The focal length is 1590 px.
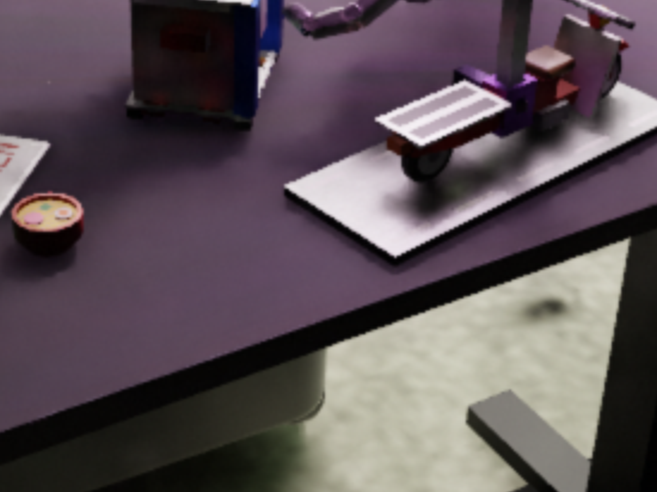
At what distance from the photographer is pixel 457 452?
2045 mm

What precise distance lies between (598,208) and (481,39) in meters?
0.26

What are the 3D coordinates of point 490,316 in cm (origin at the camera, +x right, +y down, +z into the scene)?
(23.2, 10.0, 228.8)

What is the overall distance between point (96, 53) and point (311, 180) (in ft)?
0.87

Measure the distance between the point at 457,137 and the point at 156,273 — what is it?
0.24 metres

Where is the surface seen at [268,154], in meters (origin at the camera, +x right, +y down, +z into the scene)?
(-0.044, -0.068, 1.168)

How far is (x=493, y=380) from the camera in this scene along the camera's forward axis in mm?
2168

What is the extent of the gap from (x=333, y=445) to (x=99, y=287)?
1.06 m

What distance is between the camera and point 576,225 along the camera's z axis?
110.3 cm

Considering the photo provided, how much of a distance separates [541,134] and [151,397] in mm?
390

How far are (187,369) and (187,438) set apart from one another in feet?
3.05

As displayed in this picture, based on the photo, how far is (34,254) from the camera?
3.433 ft

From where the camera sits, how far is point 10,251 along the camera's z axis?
105.1 cm

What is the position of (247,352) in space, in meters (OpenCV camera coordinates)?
(-0.050, 0.065, 0.982)

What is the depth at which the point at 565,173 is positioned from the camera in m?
1.14

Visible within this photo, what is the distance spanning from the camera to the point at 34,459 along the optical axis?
69.44 inches

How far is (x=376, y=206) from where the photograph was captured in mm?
1096

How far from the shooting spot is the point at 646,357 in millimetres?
1744
